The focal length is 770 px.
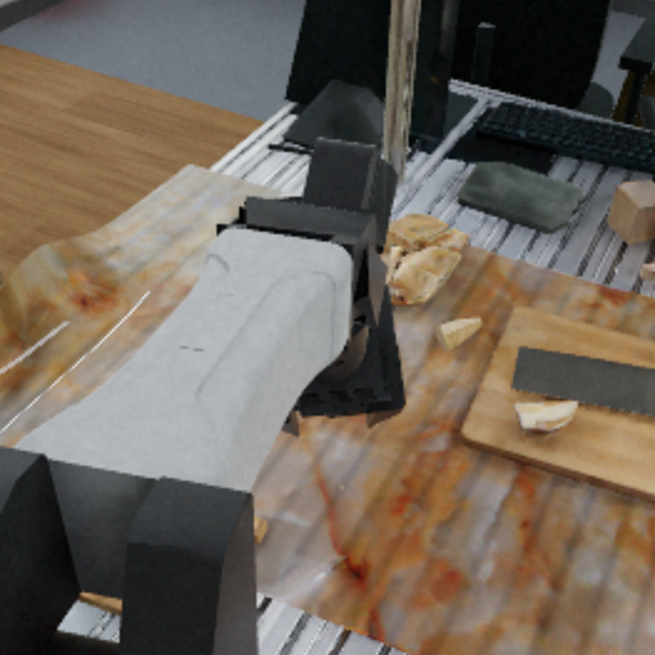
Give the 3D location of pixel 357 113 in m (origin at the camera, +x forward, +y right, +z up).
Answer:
(1.294, 0.056, 0.327)

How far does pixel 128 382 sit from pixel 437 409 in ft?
2.08

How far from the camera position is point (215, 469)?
224 mm

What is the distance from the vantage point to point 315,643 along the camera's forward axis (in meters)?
0.66

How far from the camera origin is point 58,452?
0.739ft

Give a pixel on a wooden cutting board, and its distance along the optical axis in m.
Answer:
(636,459), 0.779 m

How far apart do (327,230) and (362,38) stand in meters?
0.96

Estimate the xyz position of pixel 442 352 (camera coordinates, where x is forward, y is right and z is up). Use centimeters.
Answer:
(93.4, 14.3, -3.5)

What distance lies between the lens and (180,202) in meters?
1.18

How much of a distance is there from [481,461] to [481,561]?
12.6 centimetres

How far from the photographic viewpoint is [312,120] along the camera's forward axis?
4.283 ft

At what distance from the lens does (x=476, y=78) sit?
5.575 feet

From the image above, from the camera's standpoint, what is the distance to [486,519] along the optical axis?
0.75 metres

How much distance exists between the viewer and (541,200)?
1152 mm
